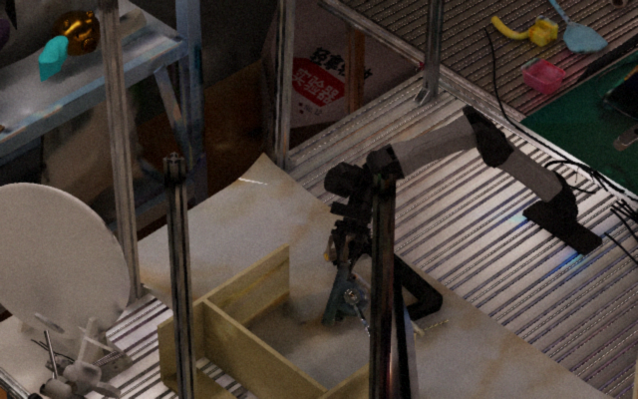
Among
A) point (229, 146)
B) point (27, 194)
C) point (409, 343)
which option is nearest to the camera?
point (409, 343)

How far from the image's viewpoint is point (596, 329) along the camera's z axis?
451.9cm

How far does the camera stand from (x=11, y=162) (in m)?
5.948

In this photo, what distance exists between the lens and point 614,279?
4644 millimetres

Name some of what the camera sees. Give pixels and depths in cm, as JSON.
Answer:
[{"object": "yellow brush", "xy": [540, 36], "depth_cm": 536.3}, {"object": "light blue utensil", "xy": [579, 39], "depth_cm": 537.0}, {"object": "pink basket", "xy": [535, 74], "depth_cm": 528.8}]

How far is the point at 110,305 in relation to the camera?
4.282m

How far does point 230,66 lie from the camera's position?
21.021ft

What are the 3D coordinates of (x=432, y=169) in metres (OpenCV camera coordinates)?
(0.277, -0.074, 4.938)

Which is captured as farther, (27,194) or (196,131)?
(196,131)

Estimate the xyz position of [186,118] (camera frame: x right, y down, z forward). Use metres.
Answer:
(-0.376, -0.231, 5.739)

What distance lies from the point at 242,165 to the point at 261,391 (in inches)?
72.55

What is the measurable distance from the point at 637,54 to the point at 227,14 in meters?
1.464

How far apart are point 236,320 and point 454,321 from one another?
49.0 cm

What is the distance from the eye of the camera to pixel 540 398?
4358mm

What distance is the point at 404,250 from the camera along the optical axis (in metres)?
4.714

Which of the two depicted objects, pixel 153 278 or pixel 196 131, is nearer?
pixel 153 278

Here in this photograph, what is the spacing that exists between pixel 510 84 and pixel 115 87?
1.441 metres

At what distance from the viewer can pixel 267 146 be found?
6.071 meters
